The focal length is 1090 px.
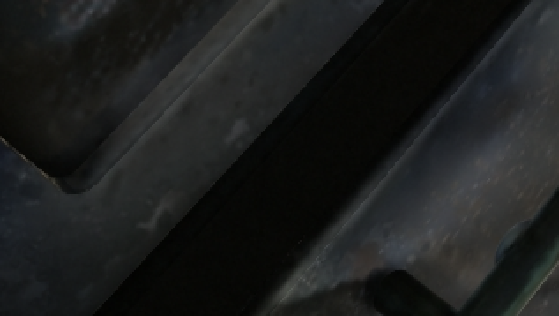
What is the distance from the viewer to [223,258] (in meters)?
0.289

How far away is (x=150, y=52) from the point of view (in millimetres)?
262

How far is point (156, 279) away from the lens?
0.913 ft

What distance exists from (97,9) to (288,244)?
9.0cm

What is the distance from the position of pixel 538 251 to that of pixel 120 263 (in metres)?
0.121

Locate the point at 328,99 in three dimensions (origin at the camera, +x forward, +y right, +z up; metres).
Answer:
(0.286, 0.013, 0.015)

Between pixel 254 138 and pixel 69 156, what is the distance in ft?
0.157

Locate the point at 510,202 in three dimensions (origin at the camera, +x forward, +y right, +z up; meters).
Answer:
(0.357, 0.077, -0.015)

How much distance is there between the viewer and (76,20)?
24.6 centimetres

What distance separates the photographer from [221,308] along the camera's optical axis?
297 mm

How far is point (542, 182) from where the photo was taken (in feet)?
1.195

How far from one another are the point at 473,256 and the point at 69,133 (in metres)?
0.155

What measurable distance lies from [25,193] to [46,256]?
0.064 ft

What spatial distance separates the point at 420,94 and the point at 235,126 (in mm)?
61

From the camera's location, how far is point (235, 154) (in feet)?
0.920

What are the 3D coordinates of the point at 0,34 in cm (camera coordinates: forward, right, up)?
(23.7, -5.9, 2.6)

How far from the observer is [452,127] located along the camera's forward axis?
32.2cm

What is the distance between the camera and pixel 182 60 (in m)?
0.267
